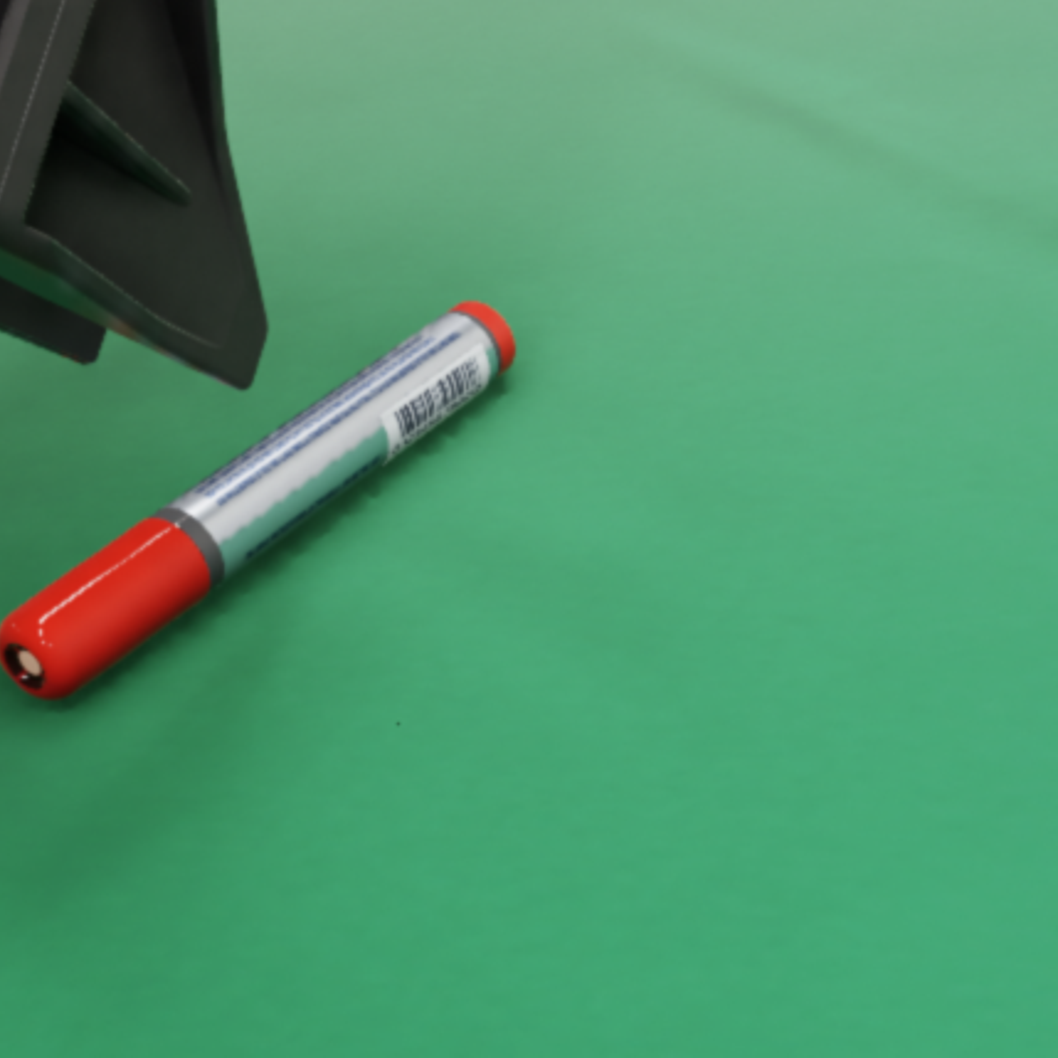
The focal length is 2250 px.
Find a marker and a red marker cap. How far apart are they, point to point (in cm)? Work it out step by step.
Marker: pixel (334, 459), depth: about 41.9 cm
Red marker cap: pixel (149, 553), depth: about 38.6 cm
Difference in the image plane: about 3.0 cm
Depth difference = 41.9 - 38.6 = 3.3 cm
Distance = sqrt(difference in the image plane^2 + depth difference^2) = sqrt(3.0^2 + 3.3^2) = 4.5 cm
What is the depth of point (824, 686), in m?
0.35
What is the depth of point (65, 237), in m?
0.34
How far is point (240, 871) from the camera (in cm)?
33.1
